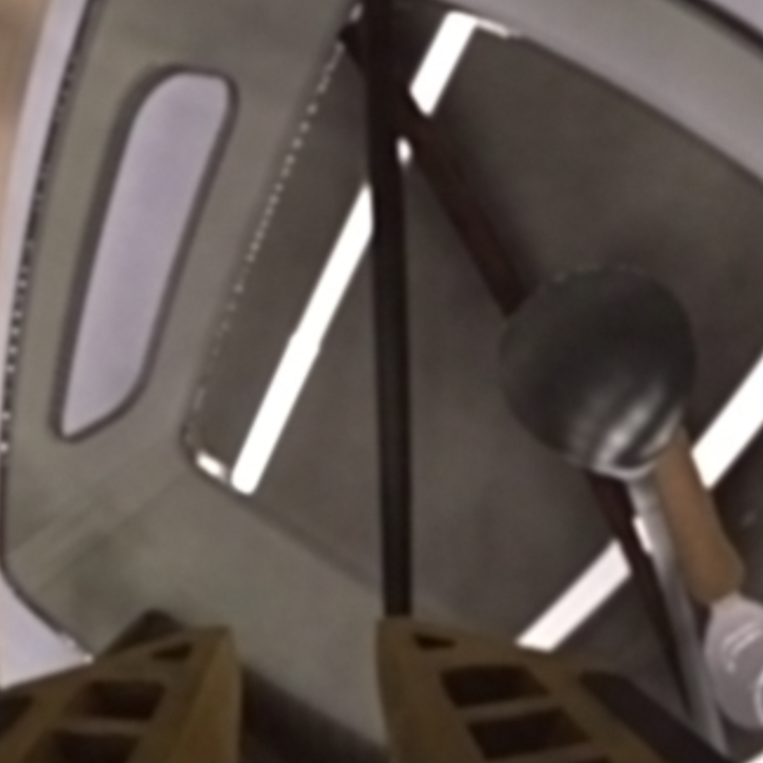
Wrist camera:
To be level with the utensil seen at <747, 648>, the gripper must still advance 18mm.
The in-plane displacement between the gripper axis and the utensil seen at <747, 648> amounts to 118mm to the right and 44mm down.
Using the gripper's own axes, the move from the fingertips to the brown wooden chopstick seen at <500, 283> is 43mm to the right, 47mm up and 52mm forward.
